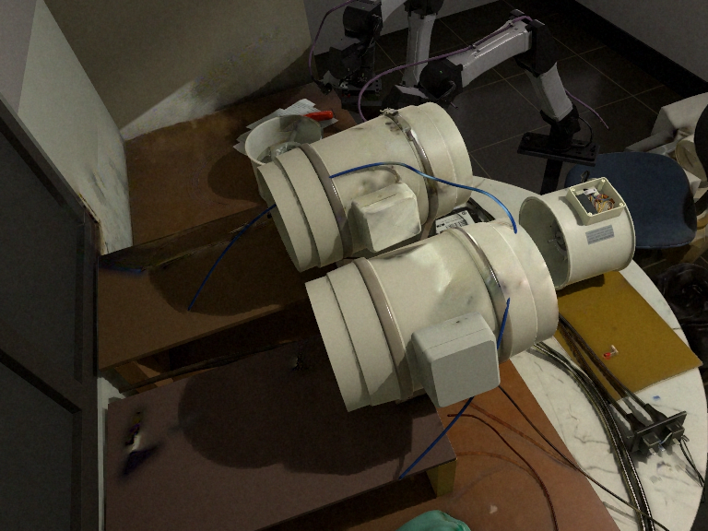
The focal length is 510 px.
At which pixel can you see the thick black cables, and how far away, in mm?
[568,337], 1066 mm

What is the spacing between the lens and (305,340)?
904 millimetres

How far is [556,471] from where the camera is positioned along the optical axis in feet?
2.915

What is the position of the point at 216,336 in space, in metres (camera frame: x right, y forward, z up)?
(-0.311, 1.155, -0.159)

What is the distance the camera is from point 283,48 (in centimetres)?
165.8

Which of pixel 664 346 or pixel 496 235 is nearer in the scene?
pixel 496 235

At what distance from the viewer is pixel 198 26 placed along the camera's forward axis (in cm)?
152.5

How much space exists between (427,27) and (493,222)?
0.833 m

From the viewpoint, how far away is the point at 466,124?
279.4 cm

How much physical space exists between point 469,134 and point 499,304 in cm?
226.4

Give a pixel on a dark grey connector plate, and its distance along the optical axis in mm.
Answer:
[651, 443], 878 mm

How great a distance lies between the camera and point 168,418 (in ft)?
2.776

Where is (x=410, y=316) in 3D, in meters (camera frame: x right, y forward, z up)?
(0.072, 0.647, -0.065)

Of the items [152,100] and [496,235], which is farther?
[152,100]

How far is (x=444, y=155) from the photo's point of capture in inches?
32.18

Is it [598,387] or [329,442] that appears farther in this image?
[598,387]

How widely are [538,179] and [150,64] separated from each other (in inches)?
69.78

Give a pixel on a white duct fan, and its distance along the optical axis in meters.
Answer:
(395,340), 0.638 meters

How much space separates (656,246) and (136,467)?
5.143 feet

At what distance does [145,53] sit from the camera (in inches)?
60.32
